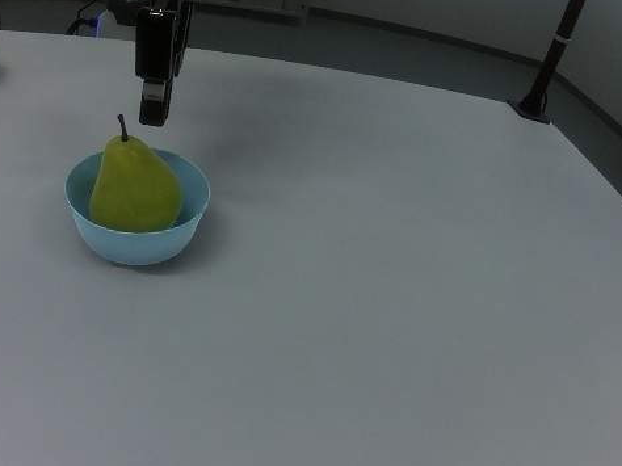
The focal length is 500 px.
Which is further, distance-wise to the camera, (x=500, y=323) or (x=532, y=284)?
(x=532, y=284)

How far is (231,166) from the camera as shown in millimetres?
519

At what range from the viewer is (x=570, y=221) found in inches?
23.79

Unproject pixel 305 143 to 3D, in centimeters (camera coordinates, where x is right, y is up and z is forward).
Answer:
(-0.7, 10.6, 59.2)

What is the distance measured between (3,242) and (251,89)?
0.418m

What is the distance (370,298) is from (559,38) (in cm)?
67.6

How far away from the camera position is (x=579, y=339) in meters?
0.433

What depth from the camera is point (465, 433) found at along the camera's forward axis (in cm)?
33.1

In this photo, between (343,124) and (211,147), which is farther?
(343,124)

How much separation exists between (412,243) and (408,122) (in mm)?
283

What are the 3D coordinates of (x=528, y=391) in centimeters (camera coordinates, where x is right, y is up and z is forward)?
(17.7, -13.2, 37.2)

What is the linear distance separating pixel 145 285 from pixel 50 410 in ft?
0.414

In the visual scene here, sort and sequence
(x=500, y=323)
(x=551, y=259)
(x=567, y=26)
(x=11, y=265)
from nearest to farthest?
(x=11, y=265) → (x=500, y=323) → (x=551, y=259) → (x=567, y=26)

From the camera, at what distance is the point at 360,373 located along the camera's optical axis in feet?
1.166

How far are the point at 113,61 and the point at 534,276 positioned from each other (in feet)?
2.029

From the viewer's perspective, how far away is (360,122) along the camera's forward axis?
673 mm

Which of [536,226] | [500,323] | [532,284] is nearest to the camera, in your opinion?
[500,323]

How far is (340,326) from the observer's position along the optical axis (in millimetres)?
386

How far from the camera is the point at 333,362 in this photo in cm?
35.7

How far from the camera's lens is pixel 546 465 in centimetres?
32.0

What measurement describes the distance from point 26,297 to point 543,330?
438 mm

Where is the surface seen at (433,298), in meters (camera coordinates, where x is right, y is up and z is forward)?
(0.108, -0.059, 0.435)

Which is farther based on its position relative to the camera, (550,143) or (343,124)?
(550,143)
